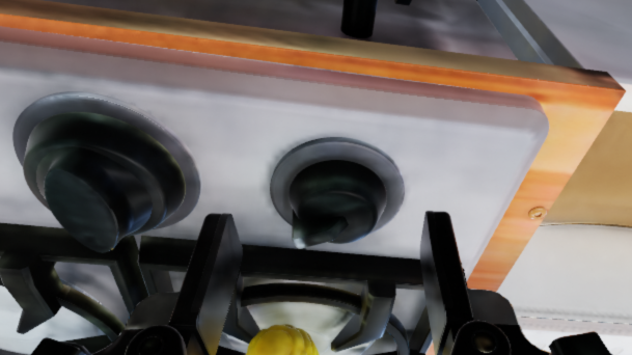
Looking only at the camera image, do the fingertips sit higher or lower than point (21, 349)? In the camera image, the fingertips appear higher than point (21, 349).
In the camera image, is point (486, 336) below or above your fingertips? Point (486, 336) appears below the fingertips in the camera image.
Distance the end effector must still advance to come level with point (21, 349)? Roughly 0.7cm ahead of the tips.
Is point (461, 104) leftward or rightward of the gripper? Pretty sure it's right.
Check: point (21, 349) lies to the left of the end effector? yep
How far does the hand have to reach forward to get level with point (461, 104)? 2.1cm forward.
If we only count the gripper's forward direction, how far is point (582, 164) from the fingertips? It's 11.8cm.
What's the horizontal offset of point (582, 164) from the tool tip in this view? Best guess: 16.2cm right.
